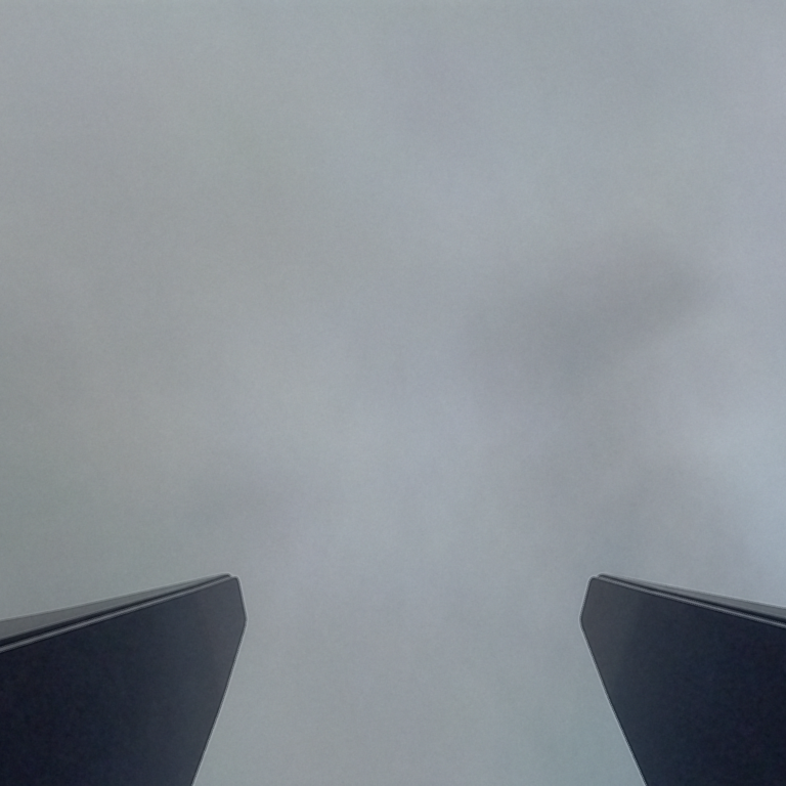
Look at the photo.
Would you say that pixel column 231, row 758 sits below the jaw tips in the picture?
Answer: yes
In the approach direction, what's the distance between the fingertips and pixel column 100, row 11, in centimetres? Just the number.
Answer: 12.5
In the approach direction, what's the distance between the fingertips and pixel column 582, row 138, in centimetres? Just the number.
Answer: 23.3
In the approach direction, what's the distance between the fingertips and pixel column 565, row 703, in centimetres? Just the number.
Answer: 6.5
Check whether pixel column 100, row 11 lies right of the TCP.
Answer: no
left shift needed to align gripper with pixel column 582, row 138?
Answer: no
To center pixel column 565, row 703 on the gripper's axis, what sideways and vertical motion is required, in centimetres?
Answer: 6.9 to the right, 14.2 down
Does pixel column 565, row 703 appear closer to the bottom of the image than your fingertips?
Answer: yes
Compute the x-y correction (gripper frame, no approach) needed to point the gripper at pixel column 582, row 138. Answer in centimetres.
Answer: 9.5 to the right, 6.8 up
